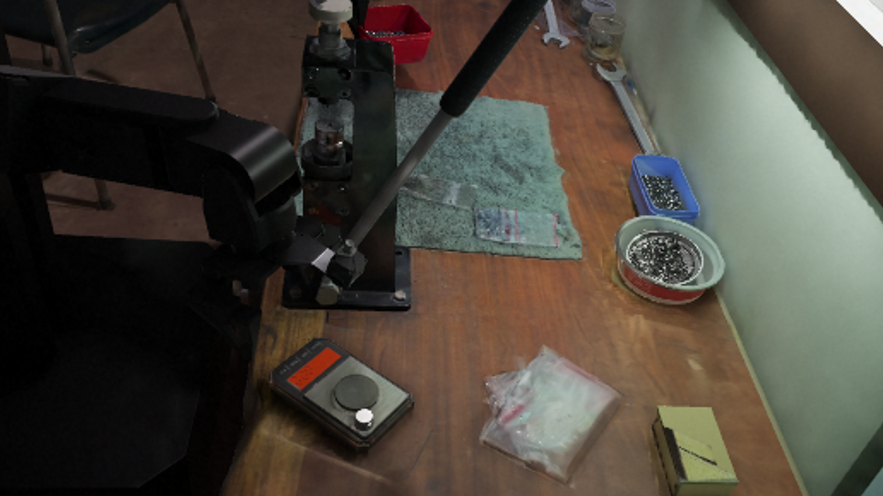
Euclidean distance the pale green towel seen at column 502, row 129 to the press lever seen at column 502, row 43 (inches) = 22.5
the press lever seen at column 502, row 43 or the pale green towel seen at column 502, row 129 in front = press lever
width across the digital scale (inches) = 3.3
